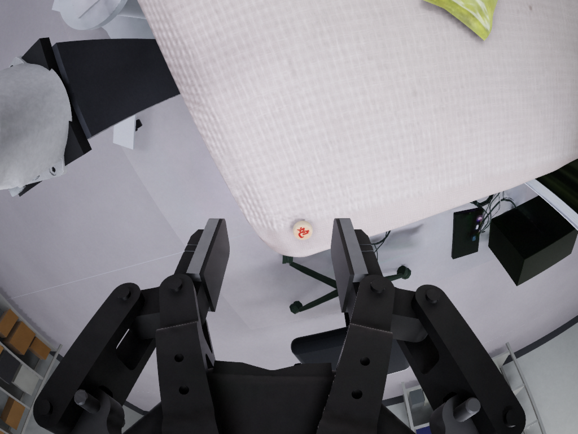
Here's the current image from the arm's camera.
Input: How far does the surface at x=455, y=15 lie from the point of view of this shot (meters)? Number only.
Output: 0.189
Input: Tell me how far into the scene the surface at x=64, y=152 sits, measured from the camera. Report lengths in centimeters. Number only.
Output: 26.8
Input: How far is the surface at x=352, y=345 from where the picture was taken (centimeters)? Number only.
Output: 6.2
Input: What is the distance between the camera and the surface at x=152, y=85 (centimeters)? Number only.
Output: 43.5
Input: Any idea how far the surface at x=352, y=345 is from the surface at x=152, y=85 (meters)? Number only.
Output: 0.540
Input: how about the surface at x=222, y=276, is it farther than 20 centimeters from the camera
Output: No
